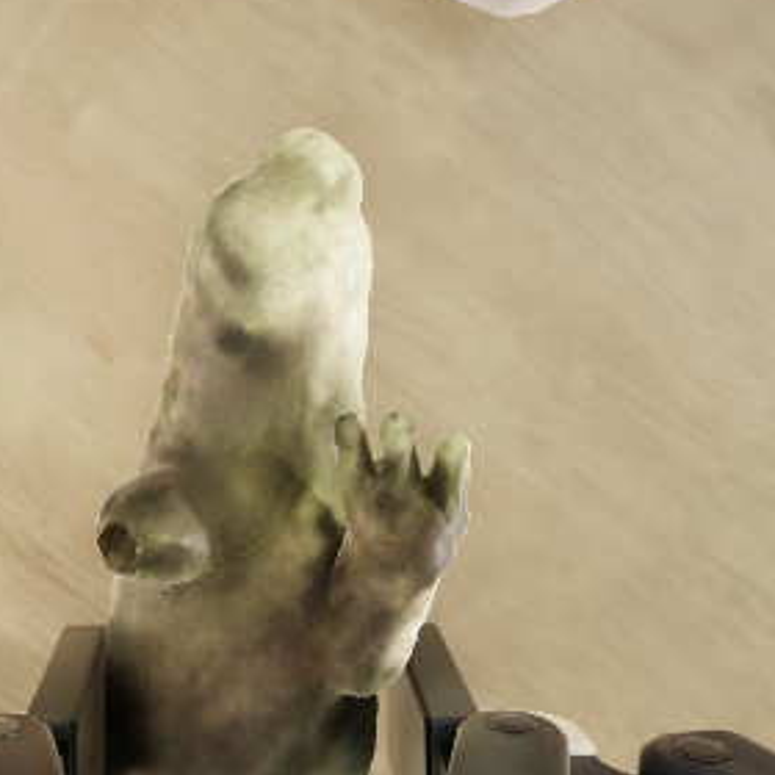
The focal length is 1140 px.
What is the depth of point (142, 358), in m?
0.224
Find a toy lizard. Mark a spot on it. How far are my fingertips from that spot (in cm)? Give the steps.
Where the fingertips would meet: at (252, 694), depth: about 16.9 cm
Toy lizard: at (244, 577), depth: about 14.2 cm
Ahead = object depth - fingertip depth = 14.2 - 16.9 = -2.7 cm
Right of the fingertips: about -0.1 cm
Down from the fingertips: about -2.3 cm
Straight-line distance = sqrt(ahead^2 + right^2 + down^2) = sqrt((-2.7)^2 + (-0.1)^2 + (-2.3)^2) = 3.5 cm
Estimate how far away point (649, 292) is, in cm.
22.7
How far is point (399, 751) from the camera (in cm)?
15.4
